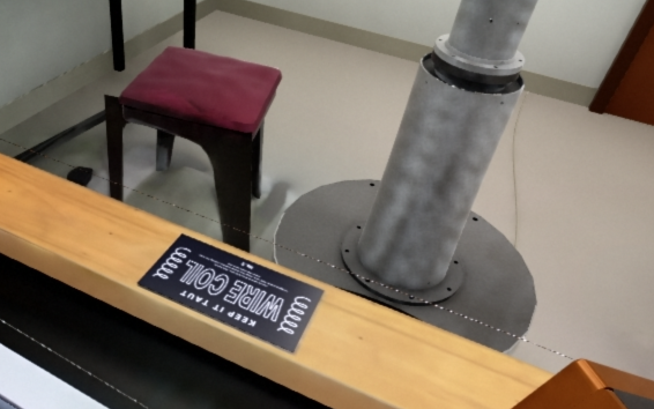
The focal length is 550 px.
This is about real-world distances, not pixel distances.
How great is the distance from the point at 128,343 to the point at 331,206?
3.140ft

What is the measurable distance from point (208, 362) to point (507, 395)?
0.170m

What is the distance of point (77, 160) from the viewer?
5.859 feet

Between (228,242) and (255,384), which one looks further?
(228,242)

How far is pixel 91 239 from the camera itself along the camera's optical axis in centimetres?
33.0

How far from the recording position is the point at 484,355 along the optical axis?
0.322 meters

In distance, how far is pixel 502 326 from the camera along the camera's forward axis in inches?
42.61

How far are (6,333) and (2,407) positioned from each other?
5.8 centimetres

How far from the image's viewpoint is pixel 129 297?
31.0 centimetres

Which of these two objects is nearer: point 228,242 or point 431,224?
point 431,224

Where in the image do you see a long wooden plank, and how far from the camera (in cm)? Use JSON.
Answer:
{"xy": [209, 285], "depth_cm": 32.0}

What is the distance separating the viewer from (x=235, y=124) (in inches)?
50.42

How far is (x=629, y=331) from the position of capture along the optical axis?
1.646 metres

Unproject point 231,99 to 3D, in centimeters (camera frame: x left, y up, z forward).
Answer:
(23.9, 25.6, 133.5)

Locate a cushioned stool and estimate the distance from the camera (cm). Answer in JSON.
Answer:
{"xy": [237, 89], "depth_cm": 137.9}

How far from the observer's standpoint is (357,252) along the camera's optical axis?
3.781ft

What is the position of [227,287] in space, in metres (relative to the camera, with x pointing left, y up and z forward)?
(0.061, -0.050, 0.322)

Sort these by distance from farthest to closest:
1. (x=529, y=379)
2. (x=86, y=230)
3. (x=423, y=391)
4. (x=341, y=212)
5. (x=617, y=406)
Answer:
(x=341, y=212)
(x=86, y=230)
(x=529, y=379)
(x=423, y=391)
(x=617, y=406)

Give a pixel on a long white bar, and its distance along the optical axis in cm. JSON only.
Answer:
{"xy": [38, 401], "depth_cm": 27.1}

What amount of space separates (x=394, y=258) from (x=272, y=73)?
69.3 centimetres
